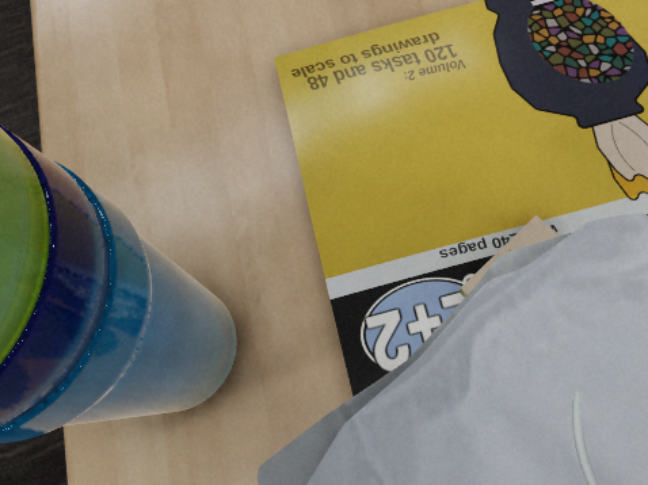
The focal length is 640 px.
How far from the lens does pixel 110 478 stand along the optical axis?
0.324 metres

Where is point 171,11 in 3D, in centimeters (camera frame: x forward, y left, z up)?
(39.5, 9.2, 14.1)

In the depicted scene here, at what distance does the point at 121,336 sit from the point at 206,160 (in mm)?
182

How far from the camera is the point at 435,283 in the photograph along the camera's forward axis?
1.009 feet

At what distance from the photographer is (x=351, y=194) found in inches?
12.87

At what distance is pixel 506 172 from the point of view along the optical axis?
1.034 ft

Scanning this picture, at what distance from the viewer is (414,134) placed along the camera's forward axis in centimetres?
32.9

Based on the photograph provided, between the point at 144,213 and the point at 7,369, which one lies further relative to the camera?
the point at 144,213

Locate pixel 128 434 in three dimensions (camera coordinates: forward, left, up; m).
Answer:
(0.328, 0.096, -0.095)

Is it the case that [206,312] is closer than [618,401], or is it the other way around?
[618,401]

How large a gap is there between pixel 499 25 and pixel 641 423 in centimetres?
23.8

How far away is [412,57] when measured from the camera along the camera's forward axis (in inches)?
13.41

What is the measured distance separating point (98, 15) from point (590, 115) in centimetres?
29.8

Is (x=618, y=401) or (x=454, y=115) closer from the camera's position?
(x=618, y=401)

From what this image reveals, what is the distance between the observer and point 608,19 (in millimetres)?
326

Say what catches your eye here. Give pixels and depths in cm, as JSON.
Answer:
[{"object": "green plastic tumbler", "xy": [12, 225], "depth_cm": 14.7}, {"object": "blue plastic tumbler", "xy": [160, 331], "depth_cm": 22.9}]

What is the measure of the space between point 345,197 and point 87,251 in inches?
6.68

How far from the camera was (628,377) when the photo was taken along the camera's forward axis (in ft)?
0.565
